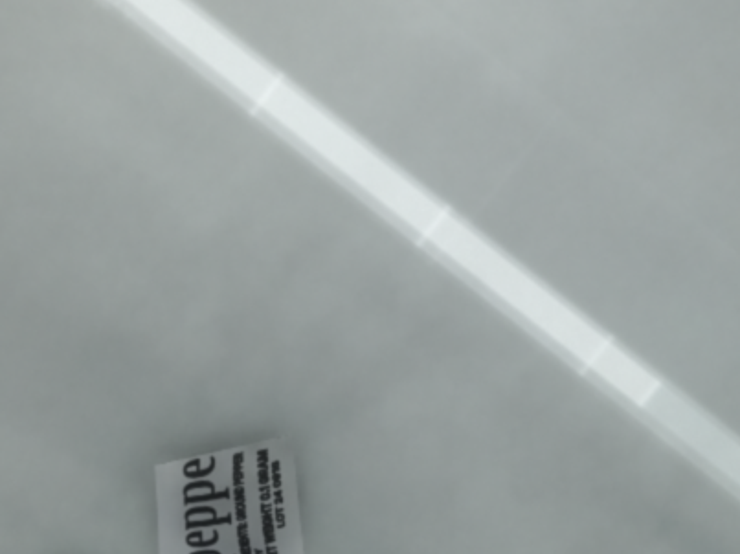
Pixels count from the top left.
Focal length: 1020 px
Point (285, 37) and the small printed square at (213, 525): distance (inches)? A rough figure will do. Roughly 3 in.
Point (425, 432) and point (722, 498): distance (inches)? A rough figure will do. Roughly 2 in.
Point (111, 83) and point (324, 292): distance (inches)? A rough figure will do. Roughly 2 in.
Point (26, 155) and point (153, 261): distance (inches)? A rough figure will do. Roughly 1 in.
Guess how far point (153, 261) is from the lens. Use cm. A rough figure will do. Roughly 17 cm.
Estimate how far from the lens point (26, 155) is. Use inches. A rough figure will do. Roughly 7 in.
